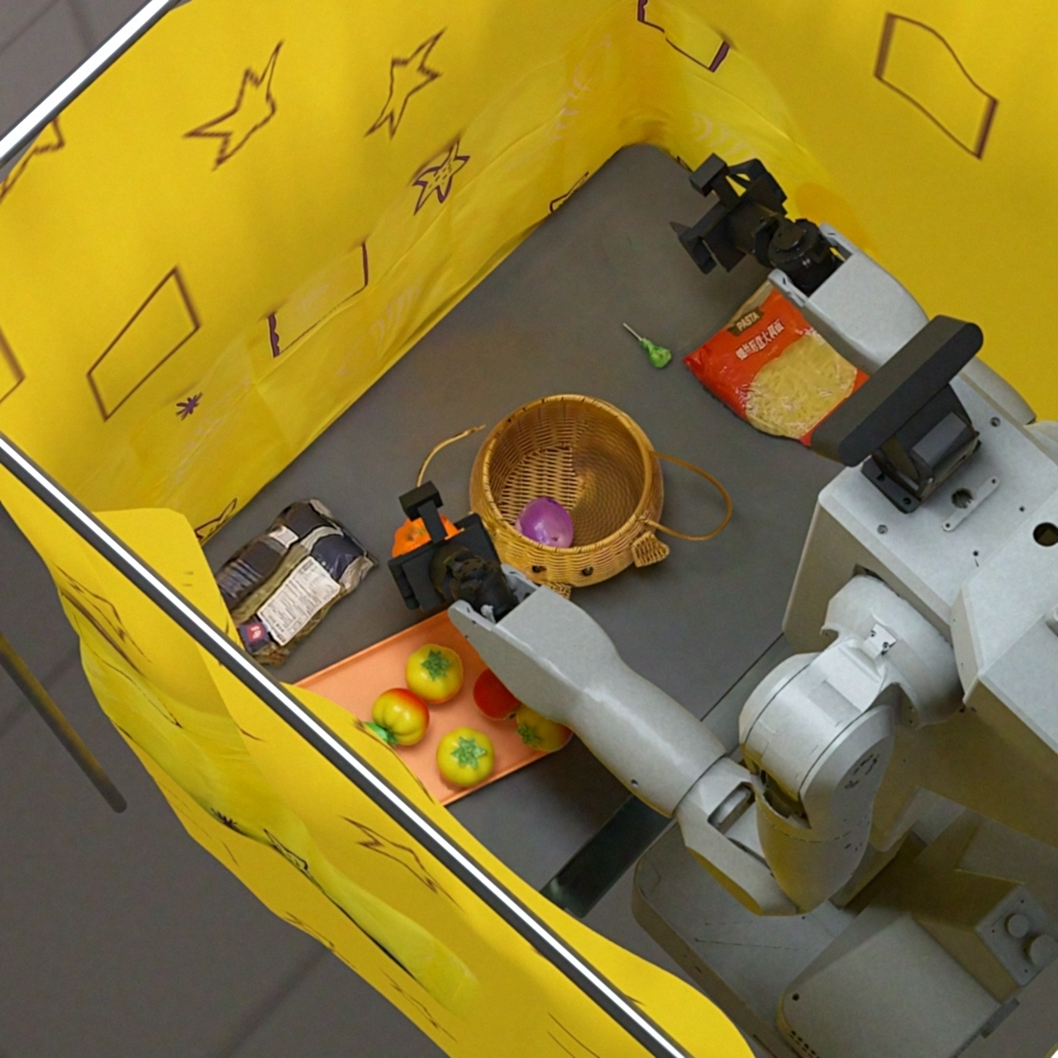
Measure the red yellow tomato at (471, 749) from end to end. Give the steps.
True size ≈ 7.2 cm
Endpoints: (444, 777), (486, 735)
Apparent size = √((486 - 444)² + (777 - 735)²) = 59 px
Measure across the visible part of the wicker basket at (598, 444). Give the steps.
True size ≈ 26.1 cm
Endpoints: (488, 433), (660, 559)
Apparent size = √((660 - 488)² + (559 - 433)²) = 213 px
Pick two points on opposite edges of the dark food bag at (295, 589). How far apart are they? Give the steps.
True size ≈ 13.3 cm
Endpoints: (248, 542), (323, 617)
Apparent size = √((323 - 248)² + (617 - 542)²) = 106 px
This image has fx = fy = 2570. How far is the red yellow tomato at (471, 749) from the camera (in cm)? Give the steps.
Distance from the camera = focal length × true size / apparent size = 2570 × 7.2 / 59 = 313.6 cm
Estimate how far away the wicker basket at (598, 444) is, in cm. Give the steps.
Distance from the camera = focal length × true size / apparent size = 2570 × 26.1 / 213 = 314.9 cm
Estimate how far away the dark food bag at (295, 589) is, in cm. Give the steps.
Distance from the camera = focal length × true size / apparent size = 2570 × 13.3 / 106 = 322.5 cm
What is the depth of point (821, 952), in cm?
347.4
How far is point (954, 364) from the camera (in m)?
2.230
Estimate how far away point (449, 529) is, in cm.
302.1
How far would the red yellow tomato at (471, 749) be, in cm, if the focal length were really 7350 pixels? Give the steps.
Distance from the camera = focal length × true size / apparent size = 7350 × 7.2 / 59 = 896.9 cm
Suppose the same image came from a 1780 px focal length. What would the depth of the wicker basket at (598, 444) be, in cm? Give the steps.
Distance from the camera = focal length × true size / apparent size = 1780 × 26.1 / 213 = 218.1 cm
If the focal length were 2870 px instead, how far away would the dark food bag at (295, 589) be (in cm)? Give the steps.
Distance from the camera = focal length × true size / apparent size = 2870 × 13.3 / 106 = 360.1 cm
